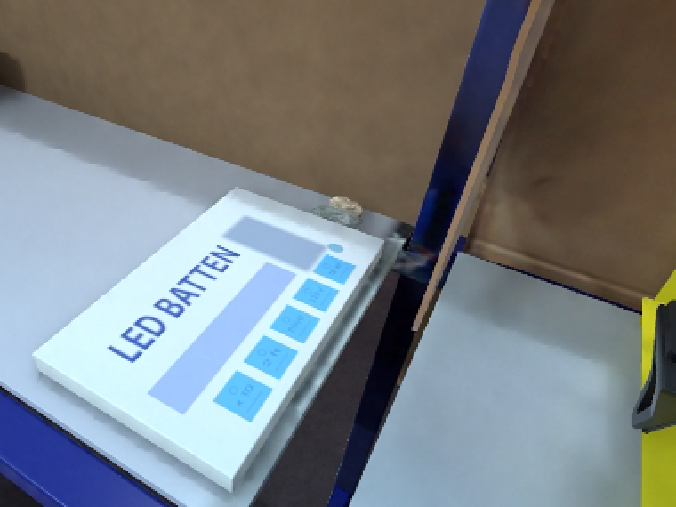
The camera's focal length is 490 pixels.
**Give me the range from the camera to the spot at pixel (x=383, y=223). (in m) Digits only.**
0.598

**how far away is the white carton at (x=164, y=338) from the camera in this shot
(in m) Digits only.**
0.382

**Which is closer: the spot at pixel (x=399, y=217), the spot at pixel (x=82, y=346)?**
spot at pixel (x=82, y=346)

**From the camera's point of view, is the spot at pixel (x=516, y=319) or the spot at pixel (x=639, y=477) farther away?**
spot at pixel (x=516, y=319)

**Give the depth of the spot at pixel (x=410, y=88) relative to the camera. (in m) Digits only.**
0.517

